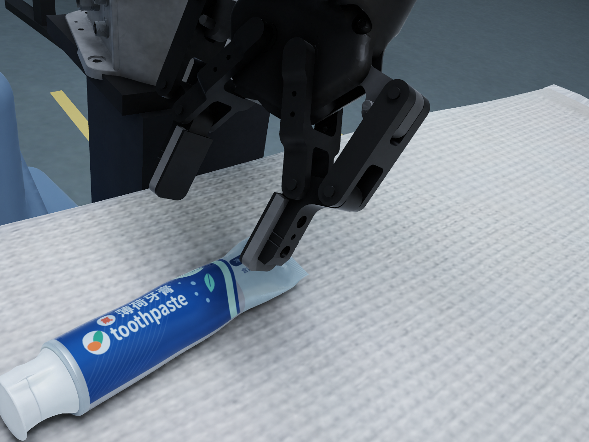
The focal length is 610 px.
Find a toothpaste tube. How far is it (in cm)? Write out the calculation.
Position in the image: (136, 335)
Edges: (128, 302), (165, 363)
Size in the image = √((165 − 128)² + (363 − 302)²) = 71 px
True size ≈ 3.6 cm
Distance from the camera = focal length × true size ÷ size in the image = 610 × 3.6 ÷ 71 = 30.9 cm
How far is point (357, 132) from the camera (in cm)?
24.9
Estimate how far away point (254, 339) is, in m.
0.342
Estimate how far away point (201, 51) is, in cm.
31.3
